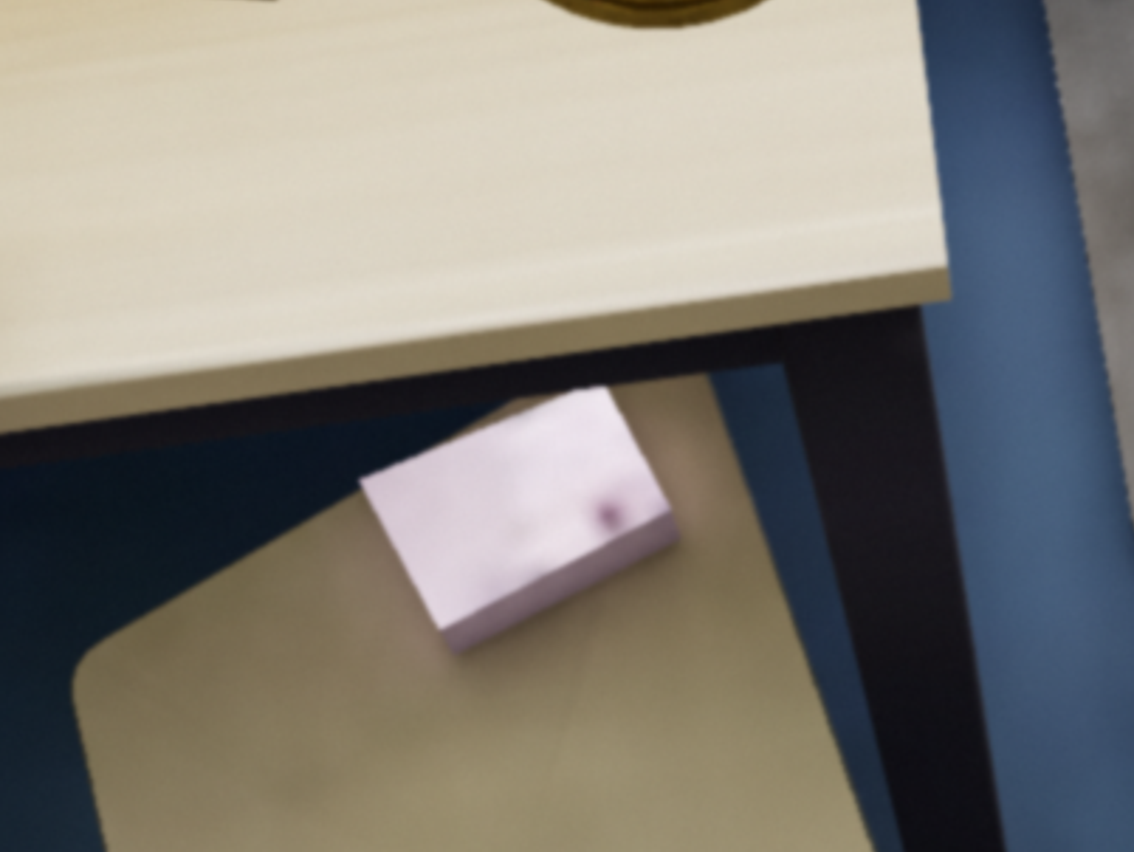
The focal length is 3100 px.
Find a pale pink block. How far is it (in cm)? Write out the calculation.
Pixel: (480, 497)
Opposite edges: (406, 568), (638, 448)
Size in the image = √((638 - 406)² + (568 - 448)²) = 261 px
Actual size ≈ 11.2 cm
Distance from the camera = focal length × actual size / size in the image = 3100 × 11.2 / 261 = 133.0 cm
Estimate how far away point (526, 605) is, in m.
1.331
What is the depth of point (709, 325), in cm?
106.4
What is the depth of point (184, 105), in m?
1.110
